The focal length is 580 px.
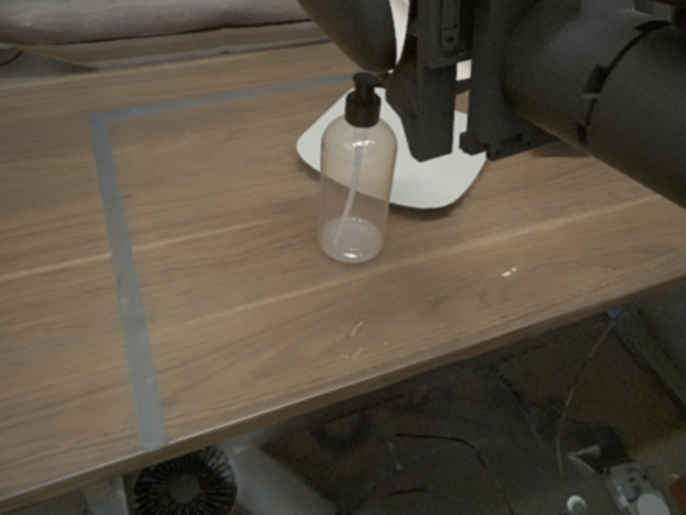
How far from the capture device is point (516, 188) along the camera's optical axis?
0.696m

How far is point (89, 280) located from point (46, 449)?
6.70 inches

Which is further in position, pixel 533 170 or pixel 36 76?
pixel 36 76

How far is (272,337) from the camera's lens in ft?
1.749

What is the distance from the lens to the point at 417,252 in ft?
2.017

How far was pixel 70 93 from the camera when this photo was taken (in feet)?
2.543

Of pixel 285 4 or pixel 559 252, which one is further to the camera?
pixel 285 4

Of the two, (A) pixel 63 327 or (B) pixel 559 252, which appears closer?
(A) pixel 63 327

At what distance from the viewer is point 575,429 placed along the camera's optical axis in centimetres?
143.1

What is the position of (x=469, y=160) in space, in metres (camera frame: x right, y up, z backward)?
(0.155, 0.119, -0.706)

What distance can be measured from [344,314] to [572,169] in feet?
1.236

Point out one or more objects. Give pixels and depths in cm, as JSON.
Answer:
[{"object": "clear dispenser bottle", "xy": [344, 237], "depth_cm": 56.9}]

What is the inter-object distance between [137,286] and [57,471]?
181 mm

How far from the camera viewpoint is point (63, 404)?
48.0cm

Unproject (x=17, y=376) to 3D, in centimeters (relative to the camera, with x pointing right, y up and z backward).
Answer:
(-27.1, -9.9, -49.5)

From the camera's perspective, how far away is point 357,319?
552 mm

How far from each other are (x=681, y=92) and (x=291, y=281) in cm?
43.2

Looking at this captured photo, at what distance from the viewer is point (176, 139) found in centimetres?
72.2
